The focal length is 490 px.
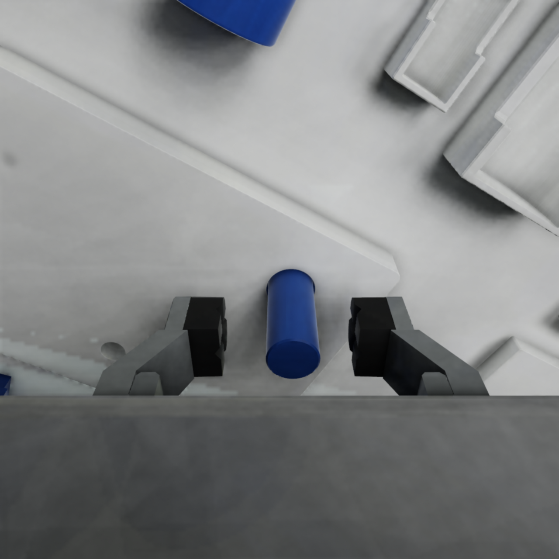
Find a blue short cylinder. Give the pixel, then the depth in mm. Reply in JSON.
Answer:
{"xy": [298, 305], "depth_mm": 150}

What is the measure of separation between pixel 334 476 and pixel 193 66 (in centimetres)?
11.8

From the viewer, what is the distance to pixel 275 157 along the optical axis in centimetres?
15.7

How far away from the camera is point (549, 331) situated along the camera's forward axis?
19.8 cm

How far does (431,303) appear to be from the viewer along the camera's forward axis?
19.0cm

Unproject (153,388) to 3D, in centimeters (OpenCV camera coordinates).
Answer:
(-2.8, 2.5, 11.0)

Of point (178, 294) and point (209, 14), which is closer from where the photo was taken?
point (209, 14)

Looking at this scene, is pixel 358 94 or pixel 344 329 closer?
pixel 358 94

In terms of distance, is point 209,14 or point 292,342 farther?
point 292,342

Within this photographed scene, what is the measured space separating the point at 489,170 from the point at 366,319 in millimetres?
70

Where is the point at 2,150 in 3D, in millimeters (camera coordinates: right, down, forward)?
(-81, -38, 142)

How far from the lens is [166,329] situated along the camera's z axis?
5.07 inches

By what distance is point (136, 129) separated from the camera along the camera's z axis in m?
0.144

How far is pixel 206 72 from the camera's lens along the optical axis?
143mm

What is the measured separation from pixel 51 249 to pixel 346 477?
0.409 feet

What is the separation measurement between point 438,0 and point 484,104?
1.34 inches

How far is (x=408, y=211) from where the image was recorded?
168 millimetres

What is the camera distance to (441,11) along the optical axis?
0.429 feet
